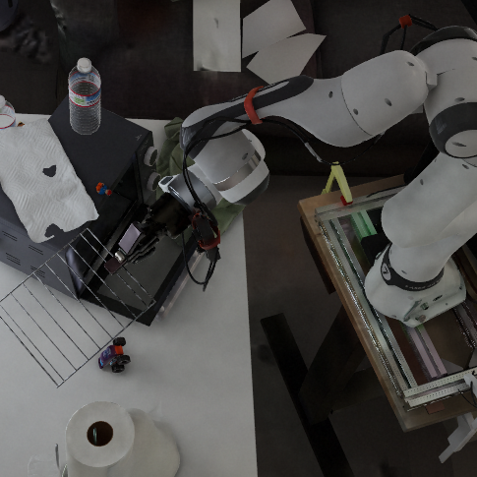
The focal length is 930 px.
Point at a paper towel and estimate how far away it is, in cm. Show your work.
Position in the image: (59, 198)
Endpoints: (8, 196), (70, 162)
Size in the image = √((70 − 8)² + (196 − 162)²) = 71 px
Actual size ≈ 15.1 cm
Distance from the camera = focal length × actual size ÷ size in the image = 930 × 15.1 ÷ 71 = 197.8 cm
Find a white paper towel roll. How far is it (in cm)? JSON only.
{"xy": [148, 440], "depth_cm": 165.2}
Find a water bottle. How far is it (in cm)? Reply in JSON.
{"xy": [85, 123], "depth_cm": 191.3}
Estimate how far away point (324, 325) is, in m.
2.87
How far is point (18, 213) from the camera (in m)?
1.84
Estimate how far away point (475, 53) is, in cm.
140.8
